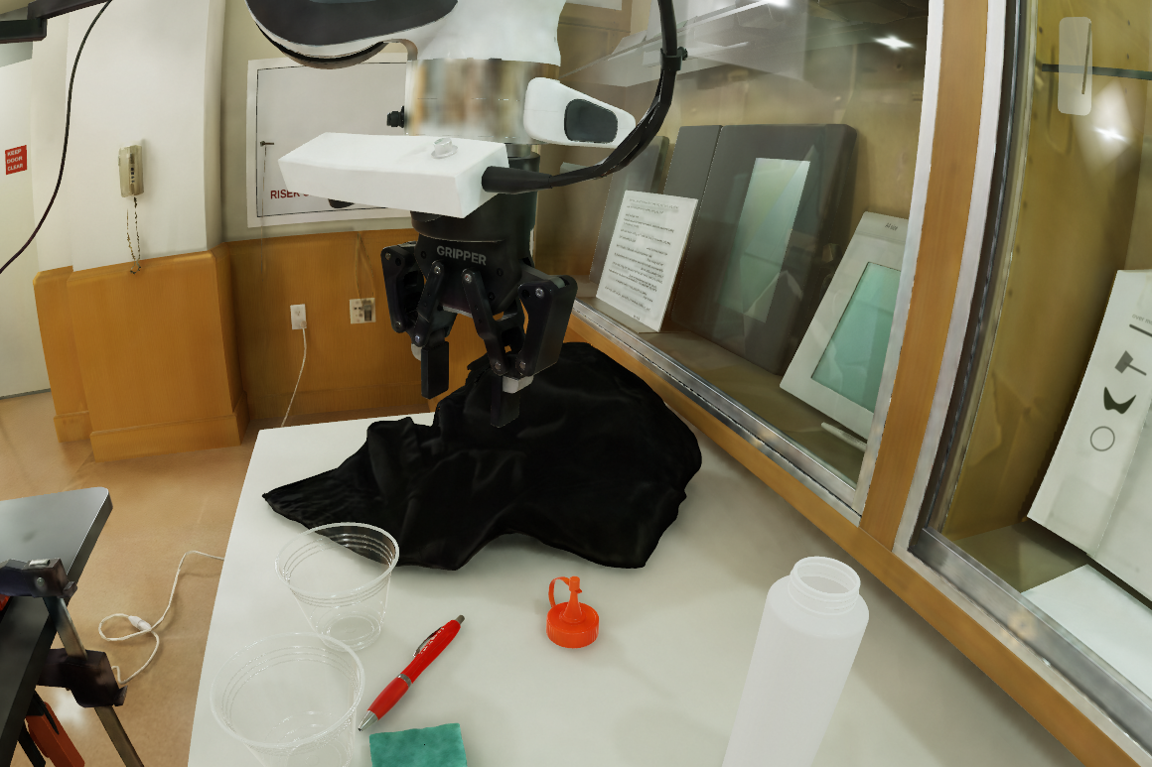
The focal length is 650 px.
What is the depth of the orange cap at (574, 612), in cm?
51.5
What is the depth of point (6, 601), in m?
0.325
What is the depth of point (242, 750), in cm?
36.3
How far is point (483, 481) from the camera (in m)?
0.609
